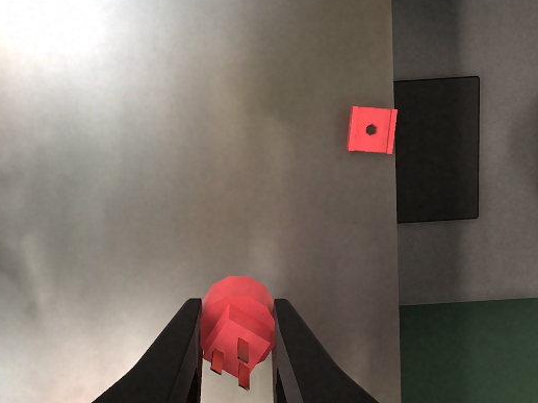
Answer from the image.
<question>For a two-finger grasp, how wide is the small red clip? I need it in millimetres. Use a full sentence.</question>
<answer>Width-wise, the small red clip comes in at 14 millimeters.</answer>
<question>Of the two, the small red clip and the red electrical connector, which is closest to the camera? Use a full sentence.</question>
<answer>Comparing the small red clip with the red electrical connector, the nearer to the camera is the red electrical connector.</answer>
